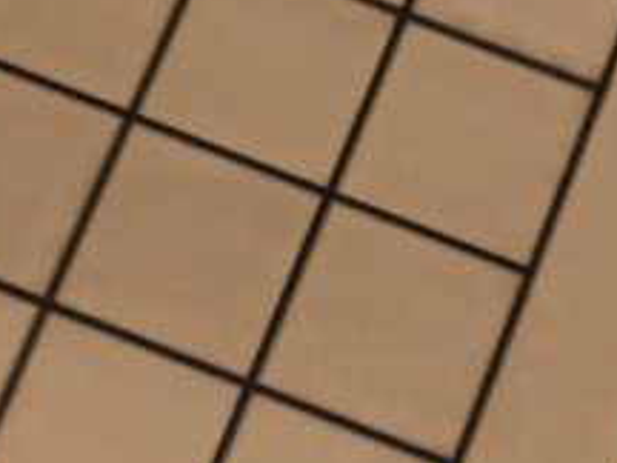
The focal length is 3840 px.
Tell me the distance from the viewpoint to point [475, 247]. 405 mm.
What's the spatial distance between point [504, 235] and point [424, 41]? 24 mm.
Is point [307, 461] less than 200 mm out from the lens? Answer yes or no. No.
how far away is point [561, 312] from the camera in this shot 403 mm.
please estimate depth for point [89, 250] 399 mm.
